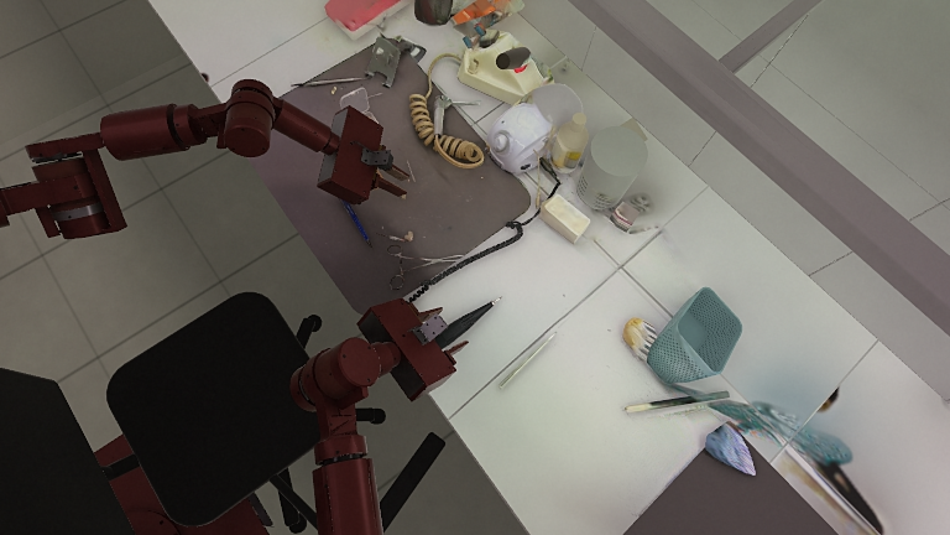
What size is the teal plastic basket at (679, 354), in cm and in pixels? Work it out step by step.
True size: about 16.2 cm
Edges: (661, 379), (730, 310)
Apparent size = sqrt((730 - 661)^2 + (379 - 310)^2) = 98 px
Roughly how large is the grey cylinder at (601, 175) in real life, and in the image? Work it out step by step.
True size: about 16.2 cm
Edges: (582, 202), (633, 131)
Apparent size = sqrt((633 - 582)^2 + (202 - 131)^2) = 87 px
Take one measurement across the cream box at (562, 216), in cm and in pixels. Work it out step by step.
True size: about 9.0 cm
Edges: (543, 201), (582, 233)
Apparent size = sqrt((582 - 543)^2 + (233 - 201)^2) = 50 px
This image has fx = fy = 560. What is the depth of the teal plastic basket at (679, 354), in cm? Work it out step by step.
Distance from the camera = focal length * true size / apparent size = 560 * 16.2 / 98 = 92.6 cm
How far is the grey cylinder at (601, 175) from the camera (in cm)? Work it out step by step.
Distance from the camera = focal length * true size / apparent size = 560 * 16.2 / 87 = 104.3 cm
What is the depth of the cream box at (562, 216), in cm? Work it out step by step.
Distance from the camera = focal length * true size / apparent size = 560 * 9.0 / 50 = 100.8 cm
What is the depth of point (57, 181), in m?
0.783
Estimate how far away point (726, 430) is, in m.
0.927
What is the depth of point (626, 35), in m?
0.582
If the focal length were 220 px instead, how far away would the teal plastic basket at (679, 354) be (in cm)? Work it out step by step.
Distance from the camera = focal length * true size / apparent size = 220 * 16.2 / 98 = 36.4 cm
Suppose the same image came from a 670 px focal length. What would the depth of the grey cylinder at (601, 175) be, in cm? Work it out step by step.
Distance from the camera = focal length * true size / apparent size = 670 * 16.2 / 87 = 124.8 cm
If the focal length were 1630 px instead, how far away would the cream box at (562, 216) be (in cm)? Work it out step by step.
Distance from the camera = focal length * true size / apparent size = 1630 * 9.0 / 50 = 293.4 cm
